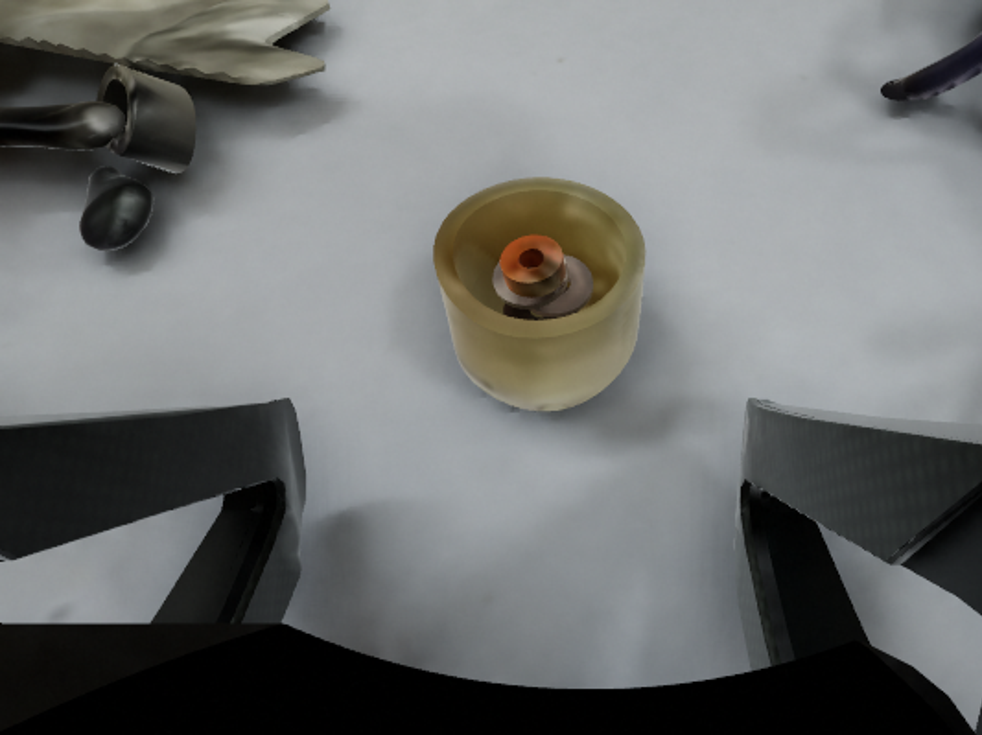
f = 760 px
the translucent yellowish round container left/right of gripper	right
hand-frame displacement to the black reel knob (mm)	71 to the left, 24 up, 43 forward
fingertips to the small metal washer at (503, 297) (mm)	25
the surface at (900, 236) lateral side relative to the gripper	right
